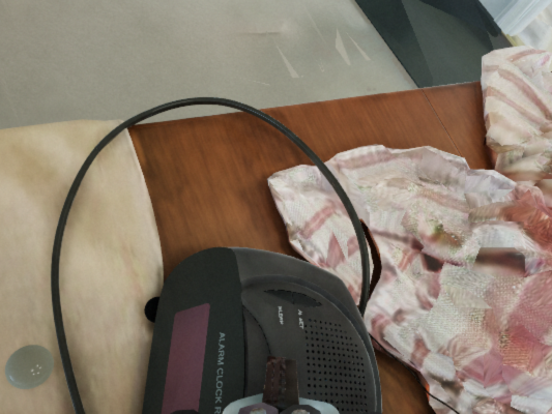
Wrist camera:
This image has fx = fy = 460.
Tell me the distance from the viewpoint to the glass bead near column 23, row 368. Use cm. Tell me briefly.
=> Roughly 20.8 centimetres from the viewpoint.
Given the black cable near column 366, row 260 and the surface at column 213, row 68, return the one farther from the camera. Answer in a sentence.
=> It's the surface at column 213, row 68.
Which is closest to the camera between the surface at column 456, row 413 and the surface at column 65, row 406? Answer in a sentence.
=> That's the surface at column 65, row 406.
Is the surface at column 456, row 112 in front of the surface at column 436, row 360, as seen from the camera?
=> No
